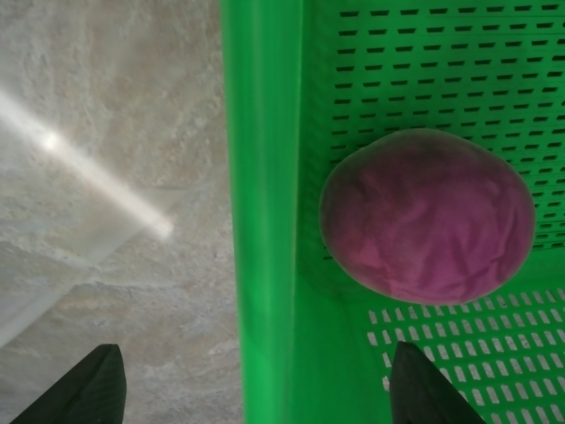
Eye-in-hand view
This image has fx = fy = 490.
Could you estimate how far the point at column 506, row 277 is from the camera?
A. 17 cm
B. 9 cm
A
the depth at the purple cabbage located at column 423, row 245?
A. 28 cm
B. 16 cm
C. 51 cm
B
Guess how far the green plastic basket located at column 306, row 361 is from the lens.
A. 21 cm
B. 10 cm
A
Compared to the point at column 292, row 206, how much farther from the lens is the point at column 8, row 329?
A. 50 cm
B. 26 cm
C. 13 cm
C
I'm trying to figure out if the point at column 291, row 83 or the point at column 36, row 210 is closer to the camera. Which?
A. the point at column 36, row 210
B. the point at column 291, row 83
B
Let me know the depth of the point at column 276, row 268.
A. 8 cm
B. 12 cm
B
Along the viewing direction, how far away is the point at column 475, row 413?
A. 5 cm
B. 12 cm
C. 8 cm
C
